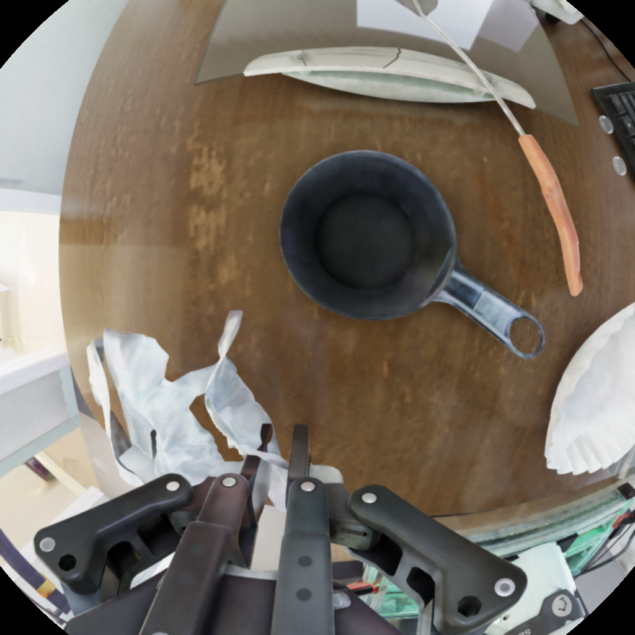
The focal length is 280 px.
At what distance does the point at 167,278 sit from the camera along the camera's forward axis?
0.20m

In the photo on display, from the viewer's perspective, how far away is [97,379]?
145 millimetres

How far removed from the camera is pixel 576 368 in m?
0.13

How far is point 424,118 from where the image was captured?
0.15 m

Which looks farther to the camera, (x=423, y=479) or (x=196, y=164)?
(x=423, y=479)

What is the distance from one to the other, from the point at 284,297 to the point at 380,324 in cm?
6.6

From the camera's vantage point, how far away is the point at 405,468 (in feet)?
0.65

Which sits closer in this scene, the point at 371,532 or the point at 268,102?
the point at 371,532

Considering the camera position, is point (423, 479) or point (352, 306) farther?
point (423, 479)

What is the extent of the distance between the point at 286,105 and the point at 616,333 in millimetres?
331

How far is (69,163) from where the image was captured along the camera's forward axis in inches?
7.54

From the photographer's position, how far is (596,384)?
0.16 metres

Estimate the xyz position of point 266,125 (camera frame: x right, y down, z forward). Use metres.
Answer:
(-0.036, -0.138, 0.164)

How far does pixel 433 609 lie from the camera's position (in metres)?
0.04

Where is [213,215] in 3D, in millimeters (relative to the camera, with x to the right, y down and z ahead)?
(-75, -74, 182)

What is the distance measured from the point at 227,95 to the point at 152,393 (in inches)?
8.65

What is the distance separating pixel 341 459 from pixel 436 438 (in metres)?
0.08
